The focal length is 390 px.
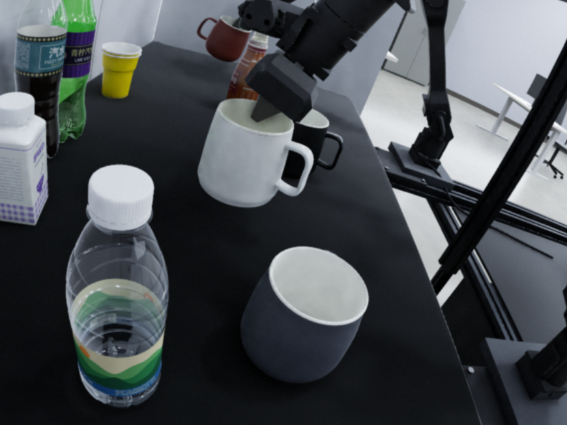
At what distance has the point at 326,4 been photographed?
12.97 inches

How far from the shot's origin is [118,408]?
24.1cm

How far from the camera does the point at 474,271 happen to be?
67.1 cm

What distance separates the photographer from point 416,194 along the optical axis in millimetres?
854

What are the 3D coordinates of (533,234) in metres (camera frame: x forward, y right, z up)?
(0.907, 0.676, -0.059)

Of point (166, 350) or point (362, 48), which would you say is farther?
point (362, 48)

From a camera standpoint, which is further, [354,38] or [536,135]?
[536,135]

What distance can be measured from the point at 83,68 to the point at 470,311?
93.4cm

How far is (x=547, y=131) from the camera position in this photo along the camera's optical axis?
0.478 m

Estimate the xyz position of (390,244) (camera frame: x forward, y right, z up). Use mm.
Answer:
(526, 148, -44)

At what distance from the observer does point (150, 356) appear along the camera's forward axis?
215 millimetres

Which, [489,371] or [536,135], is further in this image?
[536,135]

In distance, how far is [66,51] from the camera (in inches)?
15.76

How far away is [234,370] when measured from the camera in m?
0.301

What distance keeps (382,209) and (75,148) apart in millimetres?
462

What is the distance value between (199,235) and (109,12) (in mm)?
527

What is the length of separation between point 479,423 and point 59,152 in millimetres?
589

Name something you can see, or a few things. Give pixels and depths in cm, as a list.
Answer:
- clear water bottle (113, 369): 20.2 cm
- yellow paper cup (123, 73): 60.8 cm
- red mug (225, 42): 81.2 cm
- white bottle (13, 199): 32.4 cm
- cola bottle (38, 79): 36.1 cm
- grey mug (315, 290): 34.8 cm
